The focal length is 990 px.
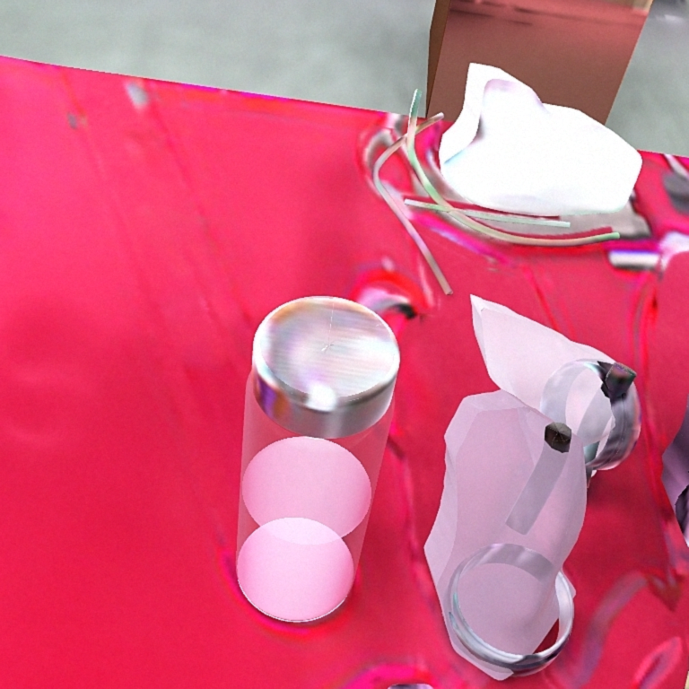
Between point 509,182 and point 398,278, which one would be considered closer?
point 398,278

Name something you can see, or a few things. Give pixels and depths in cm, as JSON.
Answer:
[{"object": "translucent plastic bag", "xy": [494, 532], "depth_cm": 54.7}]

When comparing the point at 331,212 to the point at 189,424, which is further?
the point at 331,212

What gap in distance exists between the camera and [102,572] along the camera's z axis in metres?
0.566

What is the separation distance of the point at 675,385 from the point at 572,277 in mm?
127

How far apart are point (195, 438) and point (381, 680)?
0.650ft

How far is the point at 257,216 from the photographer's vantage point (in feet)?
2.661

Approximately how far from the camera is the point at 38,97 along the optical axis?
89.1cm

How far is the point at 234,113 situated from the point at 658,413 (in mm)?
466

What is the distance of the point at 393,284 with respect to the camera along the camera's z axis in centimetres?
77.3

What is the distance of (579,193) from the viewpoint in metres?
0.848

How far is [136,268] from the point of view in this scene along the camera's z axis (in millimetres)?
749

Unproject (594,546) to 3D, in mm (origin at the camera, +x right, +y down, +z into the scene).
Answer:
(158, 128, 623)

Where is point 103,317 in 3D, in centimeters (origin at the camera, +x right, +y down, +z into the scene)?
(-17.3, -2.0, 70.8)

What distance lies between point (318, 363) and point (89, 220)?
41.1cm

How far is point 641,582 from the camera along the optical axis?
1.995ft

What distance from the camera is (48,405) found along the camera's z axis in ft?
2.118

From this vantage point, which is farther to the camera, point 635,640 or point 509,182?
point 509,182
